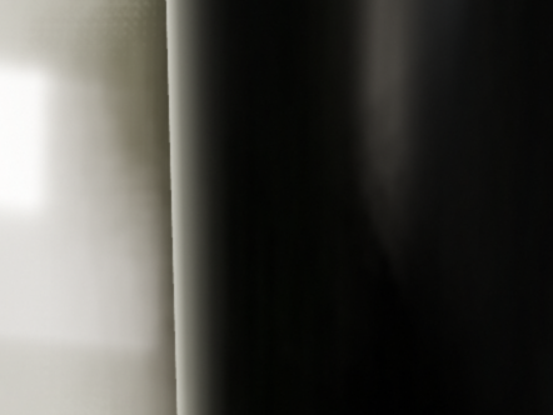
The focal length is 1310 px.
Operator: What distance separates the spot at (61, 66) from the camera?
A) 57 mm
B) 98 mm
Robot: B
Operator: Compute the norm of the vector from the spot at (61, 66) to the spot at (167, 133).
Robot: 9 mm.
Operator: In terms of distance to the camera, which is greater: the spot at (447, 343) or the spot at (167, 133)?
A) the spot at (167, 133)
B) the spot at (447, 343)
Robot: A
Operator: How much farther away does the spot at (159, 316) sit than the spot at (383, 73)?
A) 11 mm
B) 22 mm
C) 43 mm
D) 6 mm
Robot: C
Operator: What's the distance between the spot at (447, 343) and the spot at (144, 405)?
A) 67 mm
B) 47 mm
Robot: B
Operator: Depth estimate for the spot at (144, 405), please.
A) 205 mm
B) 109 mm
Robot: B
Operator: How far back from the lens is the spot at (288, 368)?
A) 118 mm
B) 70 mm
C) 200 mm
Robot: B
